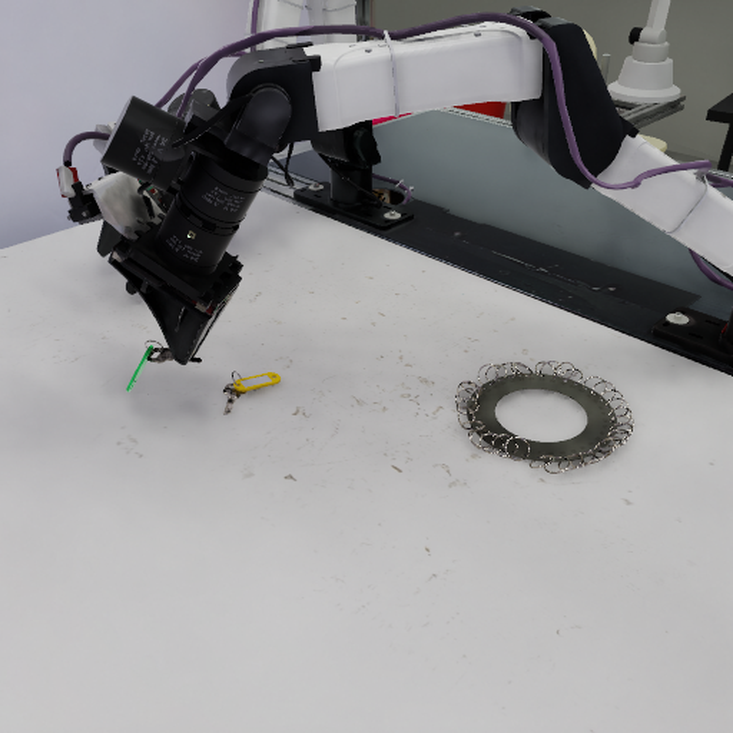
If I drew a straight line from the key at (166, 352) to pixel (358, 627), how long would it be? Spell it out.
Answer: Thirty-four centimetres.
In terms of distance from the camera, does the key at (166, 352) exceed pixel (715, 503)? Yes or no?
Answer: Yes.
Estimate the extra distance from the camera to pixel (639, 40) compared with the keyring at (494, 433). Spell it out.
Answer: Eighty-seven centimetres.
Which is closest to the camera between pixel (428, 65) and pixel (405, 202)?
Answer: Pixel (428, 65).
What's the camera depth reading for pixel (337, 32)? Spell it out.
Answer: Sixty-three centimetres.
